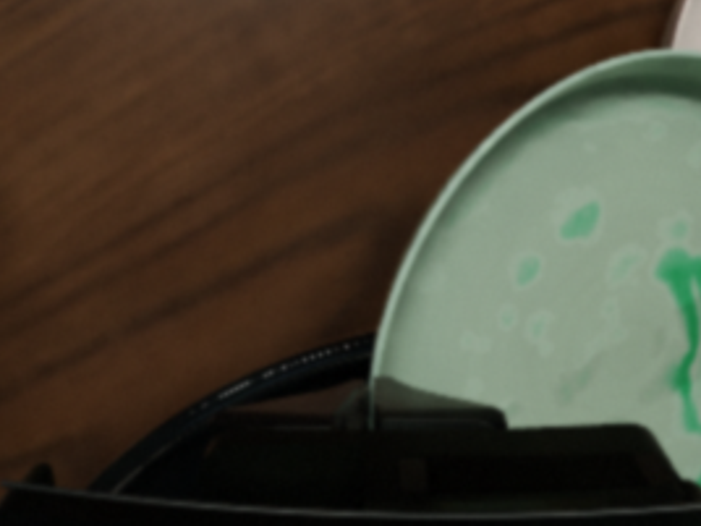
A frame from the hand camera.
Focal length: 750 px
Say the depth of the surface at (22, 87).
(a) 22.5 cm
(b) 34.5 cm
a
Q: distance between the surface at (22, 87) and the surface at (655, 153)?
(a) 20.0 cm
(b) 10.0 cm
a
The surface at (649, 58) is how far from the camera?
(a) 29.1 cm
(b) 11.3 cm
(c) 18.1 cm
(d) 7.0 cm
c
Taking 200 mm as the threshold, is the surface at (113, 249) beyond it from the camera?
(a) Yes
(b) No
a
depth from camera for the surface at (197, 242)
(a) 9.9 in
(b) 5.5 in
a
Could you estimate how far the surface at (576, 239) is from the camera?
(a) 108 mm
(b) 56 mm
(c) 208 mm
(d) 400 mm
c
